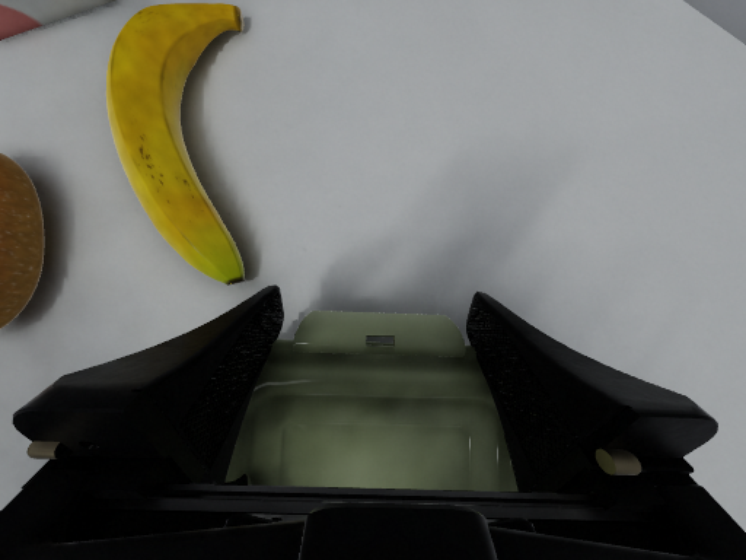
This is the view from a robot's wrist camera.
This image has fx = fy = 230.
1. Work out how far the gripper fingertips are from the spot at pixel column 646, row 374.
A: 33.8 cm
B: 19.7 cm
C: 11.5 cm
B
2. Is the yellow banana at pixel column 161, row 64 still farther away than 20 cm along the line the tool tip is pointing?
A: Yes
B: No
B
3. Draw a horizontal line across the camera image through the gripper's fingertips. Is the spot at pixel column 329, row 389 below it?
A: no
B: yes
B
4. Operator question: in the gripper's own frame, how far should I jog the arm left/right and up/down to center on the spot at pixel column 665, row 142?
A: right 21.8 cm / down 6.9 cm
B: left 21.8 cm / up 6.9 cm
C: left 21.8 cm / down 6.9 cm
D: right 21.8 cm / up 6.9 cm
D
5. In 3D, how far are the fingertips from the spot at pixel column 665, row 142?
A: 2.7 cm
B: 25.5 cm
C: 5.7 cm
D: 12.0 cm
B
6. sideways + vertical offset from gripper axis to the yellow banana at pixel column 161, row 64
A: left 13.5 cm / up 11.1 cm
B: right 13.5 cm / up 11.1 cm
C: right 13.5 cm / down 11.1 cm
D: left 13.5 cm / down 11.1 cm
A
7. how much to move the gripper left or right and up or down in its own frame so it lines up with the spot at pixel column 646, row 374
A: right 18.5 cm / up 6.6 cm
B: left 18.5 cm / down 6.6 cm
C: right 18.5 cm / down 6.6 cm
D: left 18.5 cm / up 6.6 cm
C
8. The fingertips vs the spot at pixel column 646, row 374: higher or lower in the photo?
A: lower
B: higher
B
